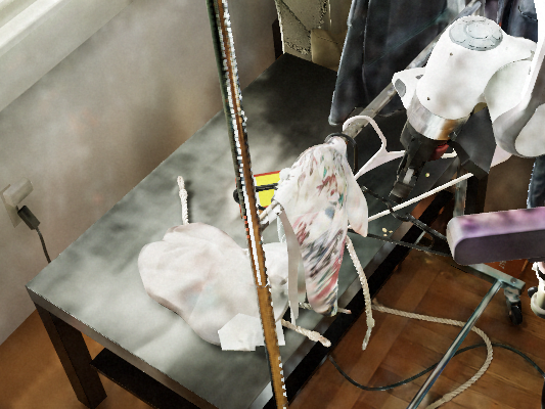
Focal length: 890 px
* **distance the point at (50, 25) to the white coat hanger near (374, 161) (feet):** 2.9
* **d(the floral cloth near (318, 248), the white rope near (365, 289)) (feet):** 1.1
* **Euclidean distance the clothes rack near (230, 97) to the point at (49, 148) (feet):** 3.8
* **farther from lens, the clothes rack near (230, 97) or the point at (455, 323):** point at (455, 323)
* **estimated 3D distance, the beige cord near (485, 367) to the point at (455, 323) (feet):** 0.5
